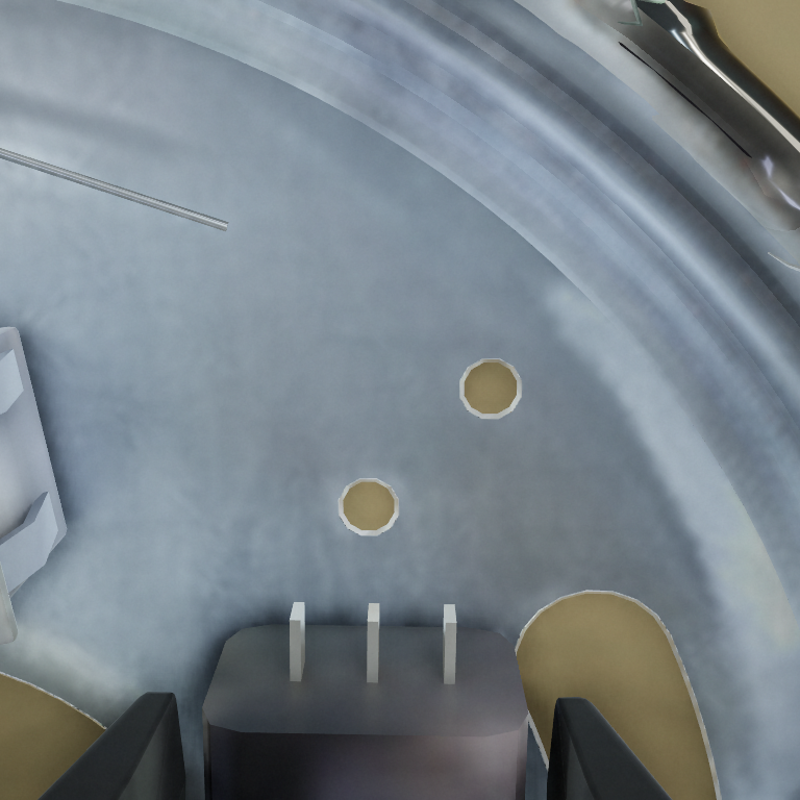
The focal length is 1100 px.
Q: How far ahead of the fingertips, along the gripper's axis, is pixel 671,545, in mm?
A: 11 millimeters
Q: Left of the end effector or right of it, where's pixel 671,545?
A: Right
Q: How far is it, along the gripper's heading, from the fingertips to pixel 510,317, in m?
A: 0.02 meters
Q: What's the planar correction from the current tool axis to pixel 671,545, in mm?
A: 31 millimeters right / 16 millimeters up
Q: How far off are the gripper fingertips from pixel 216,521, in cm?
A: 3 centimeters
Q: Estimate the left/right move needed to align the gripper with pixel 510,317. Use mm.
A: 14 millimeters right
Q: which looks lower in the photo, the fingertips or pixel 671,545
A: The fingertips
